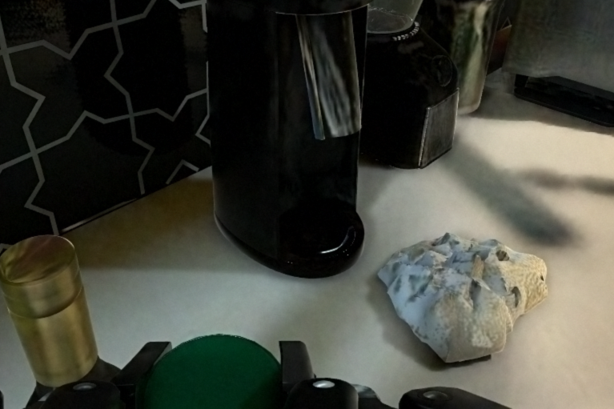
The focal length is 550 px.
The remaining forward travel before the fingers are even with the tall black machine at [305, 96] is 38.9 cm.
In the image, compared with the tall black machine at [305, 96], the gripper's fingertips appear lower.
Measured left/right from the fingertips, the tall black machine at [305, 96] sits 4.2 cm to the right.
